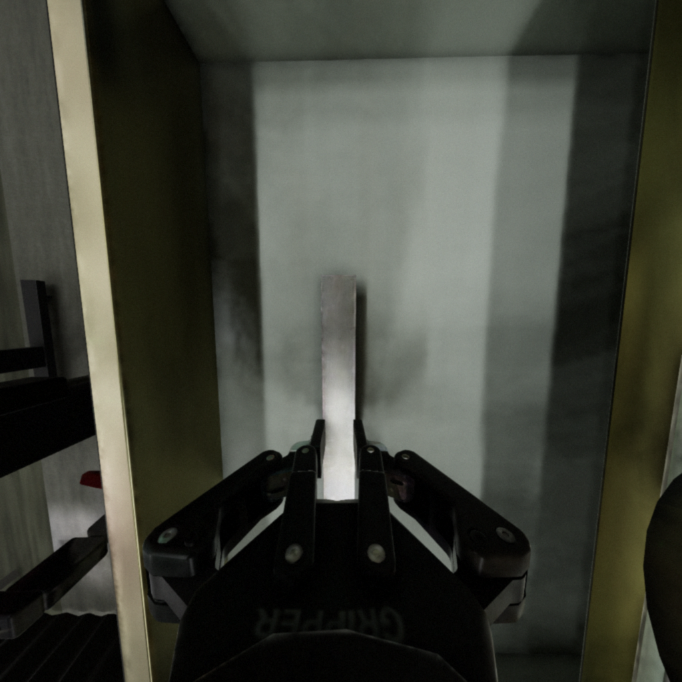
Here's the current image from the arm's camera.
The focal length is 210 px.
What is the depth value of pixel [266, 211]? (Unit: centimetres) Answer: 16.6
What is the depth value of the metal strip at [343, 414]? (Unit: centimetres) Answer: 16.4
What is the depth value of pixel [61, 524]? (Unit: centimetres) Answer: 99.7
